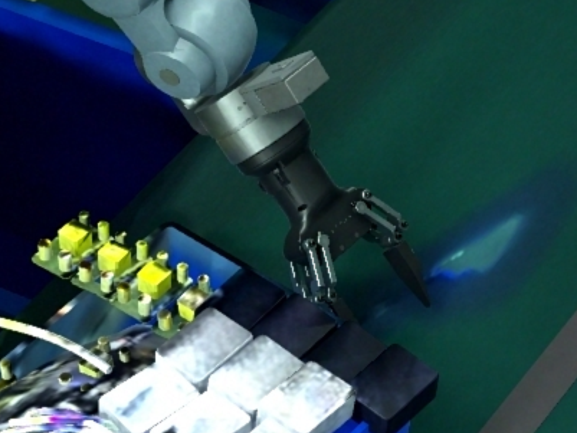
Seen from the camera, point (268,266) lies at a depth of 2.31 meters.
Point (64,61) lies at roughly 3.07 meters from the camera.
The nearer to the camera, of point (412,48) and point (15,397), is point (15,397).
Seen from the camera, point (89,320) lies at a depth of 2.16 meters.
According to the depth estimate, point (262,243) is 2.33 meters from the camera.
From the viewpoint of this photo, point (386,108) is 2.45 meters away.
